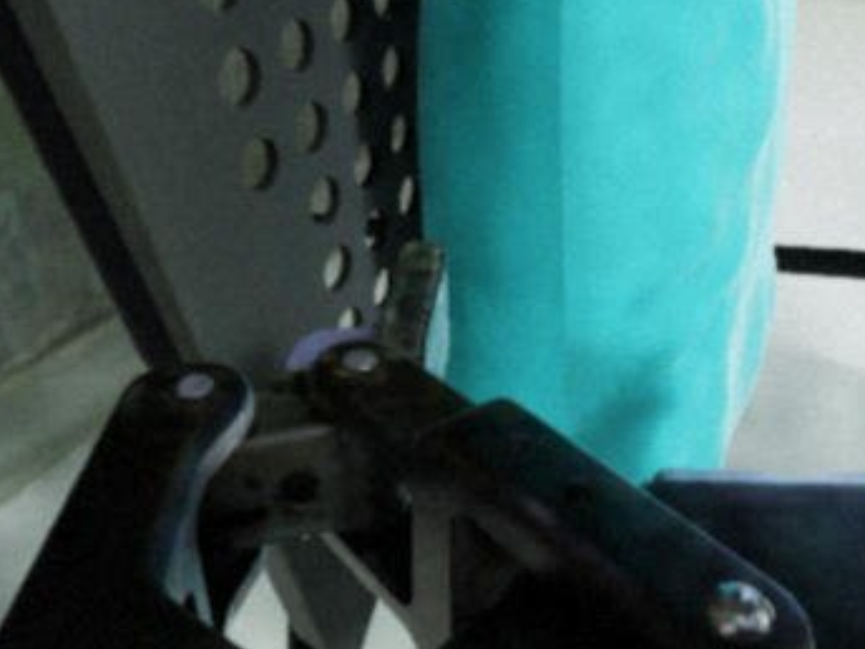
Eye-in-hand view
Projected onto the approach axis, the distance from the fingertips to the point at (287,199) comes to 0.058 m.
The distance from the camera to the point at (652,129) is 0.197 m.
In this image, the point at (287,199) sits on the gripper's left.
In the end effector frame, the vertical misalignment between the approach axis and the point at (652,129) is 0.015 m up.
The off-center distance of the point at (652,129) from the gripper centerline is 0.002 m left.
